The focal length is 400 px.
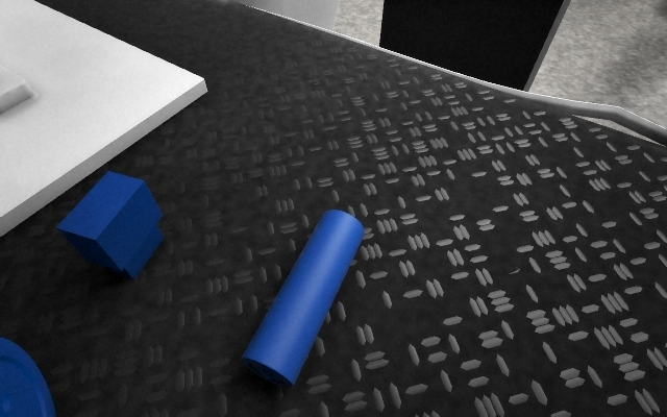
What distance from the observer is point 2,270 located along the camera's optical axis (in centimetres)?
12.5

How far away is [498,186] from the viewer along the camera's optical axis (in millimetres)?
148

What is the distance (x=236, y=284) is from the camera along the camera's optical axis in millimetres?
122

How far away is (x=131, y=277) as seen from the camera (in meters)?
0.121

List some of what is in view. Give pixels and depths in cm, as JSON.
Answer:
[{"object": "narrow blue cylinder", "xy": [303, 309], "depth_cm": 10.2}]

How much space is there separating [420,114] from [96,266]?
0.135m

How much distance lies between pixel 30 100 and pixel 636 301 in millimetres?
231

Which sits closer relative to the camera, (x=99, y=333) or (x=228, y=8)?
(x=99, y=333)

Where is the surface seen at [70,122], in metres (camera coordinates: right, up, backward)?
(-0.103, 0.034, -0.157)

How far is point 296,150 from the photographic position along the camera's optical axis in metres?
0.159

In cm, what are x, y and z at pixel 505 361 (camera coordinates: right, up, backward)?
(4.7, -4.1, -10.8)

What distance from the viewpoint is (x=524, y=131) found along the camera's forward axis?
16.6 cm

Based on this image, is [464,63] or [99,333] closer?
[99,333]

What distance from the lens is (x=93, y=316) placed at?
0.378ft

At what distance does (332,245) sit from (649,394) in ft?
0.298

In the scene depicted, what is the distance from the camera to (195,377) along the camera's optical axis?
105mm

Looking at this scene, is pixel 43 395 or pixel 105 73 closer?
pixel 43 395

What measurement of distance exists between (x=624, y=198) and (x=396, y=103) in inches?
3.72
